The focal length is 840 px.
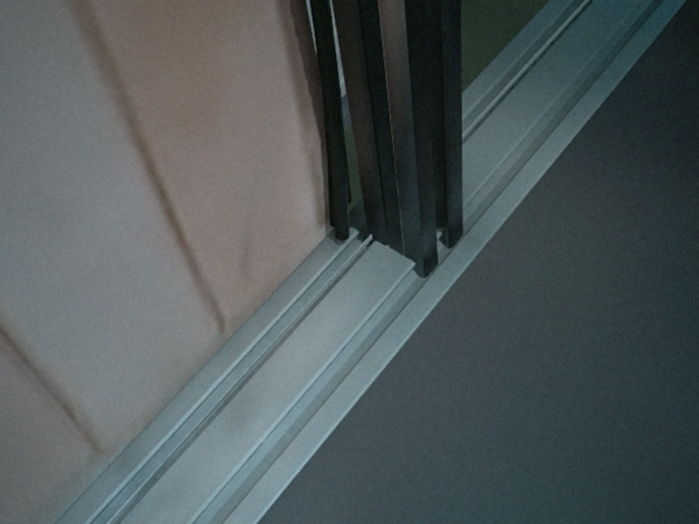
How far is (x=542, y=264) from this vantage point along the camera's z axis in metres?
0.342

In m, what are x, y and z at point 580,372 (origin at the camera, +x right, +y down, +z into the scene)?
(0.086, 0.041, 0.312)

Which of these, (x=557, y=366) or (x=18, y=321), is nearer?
(x=18, y=321)

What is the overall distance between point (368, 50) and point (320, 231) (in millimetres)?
100

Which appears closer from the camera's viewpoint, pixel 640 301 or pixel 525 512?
pixel 525 512

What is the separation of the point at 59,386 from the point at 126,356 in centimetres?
2.7

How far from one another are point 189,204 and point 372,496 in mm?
119

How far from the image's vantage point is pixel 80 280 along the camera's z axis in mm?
259

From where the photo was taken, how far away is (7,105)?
0.212 m

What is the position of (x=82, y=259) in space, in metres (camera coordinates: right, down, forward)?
(-0.081, -0.001, 0.256)

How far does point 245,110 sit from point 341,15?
47 mm

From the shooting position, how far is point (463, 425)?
0.304 meters

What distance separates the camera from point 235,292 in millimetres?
327

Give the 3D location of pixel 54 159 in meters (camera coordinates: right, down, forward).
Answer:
(-0.081, -0.028, 0.231)

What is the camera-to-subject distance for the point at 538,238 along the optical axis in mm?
350

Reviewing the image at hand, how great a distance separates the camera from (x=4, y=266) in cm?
23.4

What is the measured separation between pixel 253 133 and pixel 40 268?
88mm

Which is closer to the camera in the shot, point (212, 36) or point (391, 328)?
point (212, 36)

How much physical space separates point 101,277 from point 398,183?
11.3cm

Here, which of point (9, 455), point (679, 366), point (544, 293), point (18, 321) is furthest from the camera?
point (544, 293)

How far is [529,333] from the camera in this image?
0.324 m

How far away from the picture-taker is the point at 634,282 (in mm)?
333

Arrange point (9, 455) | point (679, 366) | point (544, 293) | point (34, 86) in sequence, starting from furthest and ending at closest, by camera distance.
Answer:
point (544, 293), point (679, 366), point (9, 455), point (34, 86)
